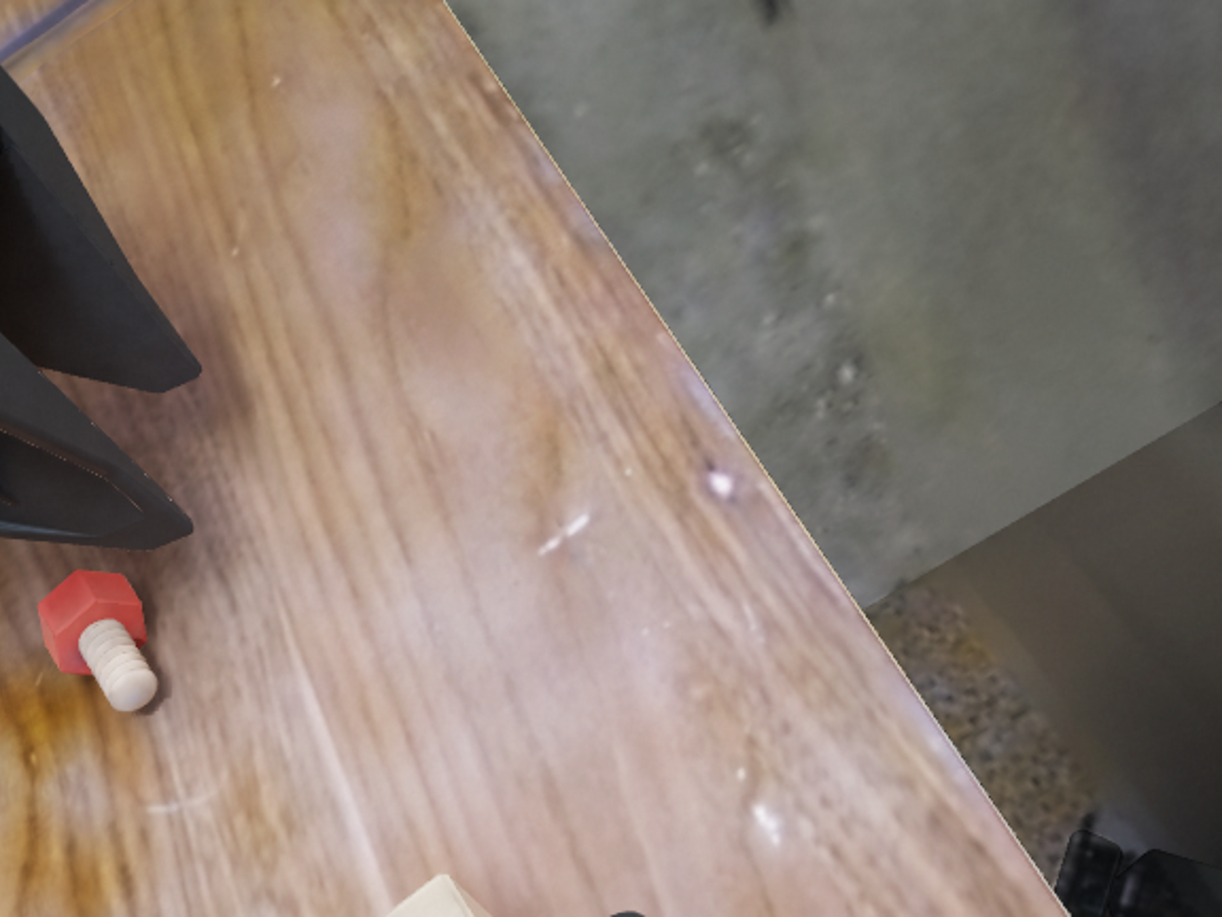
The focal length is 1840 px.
### How wide should I open the fingers to get around the red screw?
A) 2.3 centimetres
B) 3.6 centimetres
A) 2.3 centimetres

### What depth does the camera see the red screw at?
A) 4.3 centimetres
B) 19.9 centimetres
C) 9.3 centimetres
D) 42.5 centimetres
D) 42.5 centimetres

